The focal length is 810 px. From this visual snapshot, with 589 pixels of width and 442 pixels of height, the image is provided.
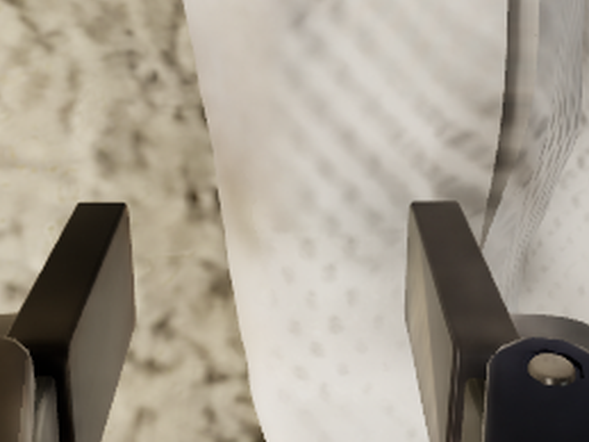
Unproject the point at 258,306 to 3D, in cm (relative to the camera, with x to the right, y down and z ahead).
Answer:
(-0.6, 1.4, 14.0)

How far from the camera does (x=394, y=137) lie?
12.2 centimetres

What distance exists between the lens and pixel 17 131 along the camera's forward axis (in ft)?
0.570

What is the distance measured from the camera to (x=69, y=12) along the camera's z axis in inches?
6.77

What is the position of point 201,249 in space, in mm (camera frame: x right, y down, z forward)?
(-22, 6, 189)

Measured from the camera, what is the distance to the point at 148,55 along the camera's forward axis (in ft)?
0.583

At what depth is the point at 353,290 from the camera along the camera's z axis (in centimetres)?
13.5

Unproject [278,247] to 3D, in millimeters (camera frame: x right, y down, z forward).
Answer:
(-3, 4, 133)

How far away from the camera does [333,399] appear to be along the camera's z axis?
0.146 metres

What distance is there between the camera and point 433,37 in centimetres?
11.8

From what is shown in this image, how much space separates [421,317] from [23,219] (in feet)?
0.341

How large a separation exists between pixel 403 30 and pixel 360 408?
2.64 inches

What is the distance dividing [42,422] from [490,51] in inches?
3.23

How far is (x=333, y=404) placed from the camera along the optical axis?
0.146 m

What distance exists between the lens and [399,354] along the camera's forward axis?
0.459 ft
